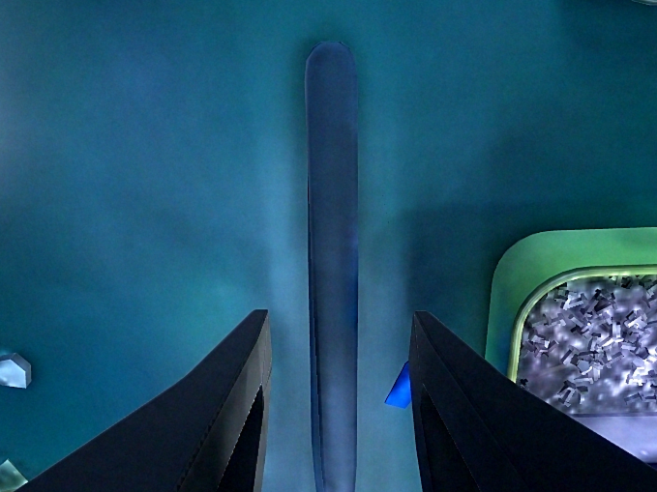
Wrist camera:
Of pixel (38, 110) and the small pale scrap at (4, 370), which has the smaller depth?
pixel (38, 110)

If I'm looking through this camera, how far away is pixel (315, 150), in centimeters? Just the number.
10.1

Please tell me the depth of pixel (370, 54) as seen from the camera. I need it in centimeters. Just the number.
9.7

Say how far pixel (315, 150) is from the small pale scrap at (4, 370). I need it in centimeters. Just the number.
8.4

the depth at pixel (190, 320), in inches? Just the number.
4.7

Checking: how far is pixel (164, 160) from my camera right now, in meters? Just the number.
0.105

